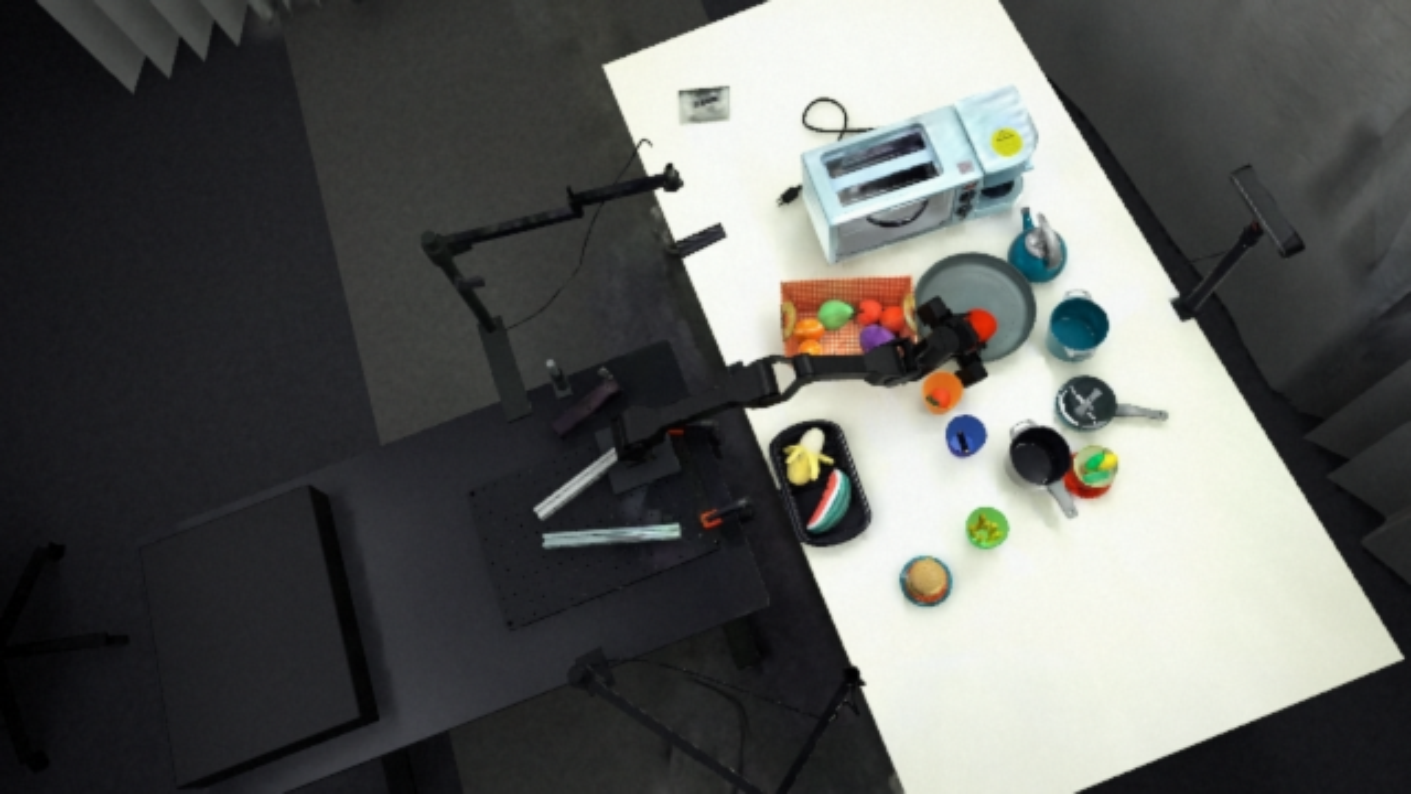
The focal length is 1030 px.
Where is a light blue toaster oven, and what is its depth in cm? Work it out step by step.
Position in the image: (964, 151)
Edges: (809, 213), (1038, 136)
Apparent span = sqrt((1038 - 809)**2 + (213 - 136)**2) = 242 px
Real span ~ 47.3 cm
Distance from the camera = focal length * real span / apparent span = 1030 * 47.3 / 242 = 201.3 cm
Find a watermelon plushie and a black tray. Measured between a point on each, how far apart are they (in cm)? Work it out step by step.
Watermelon plushie: pixel (827, 508), depth ~ 199.3 cm
Black tray: pixel (805, 501), depth ~ 205.2 cm
Gap across the image ~ 3.8 cm
Depth gap = 205.2 - 199.3 = 5.9 cm
Distance = sqrt(gap across the image**2 + depth gap**2) = sqrt(3.8**2 + 5.9**2) = 7.0 cm
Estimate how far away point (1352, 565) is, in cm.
263.2
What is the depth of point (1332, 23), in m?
2.04
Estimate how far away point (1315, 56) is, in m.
2.13
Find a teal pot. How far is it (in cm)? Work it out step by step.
Position in the image: (1085, 329)
Edges: (1056, 359), (1094, 302)
Apparent span = sqrt((1094 - 1056)**2 + (359 - 302)**2) = 69 px
Real span ~ 13.3 cm
Distance from the camera = focal length * real span / apparent span = 1030 * 13.3 / 69 = 198.5 cm
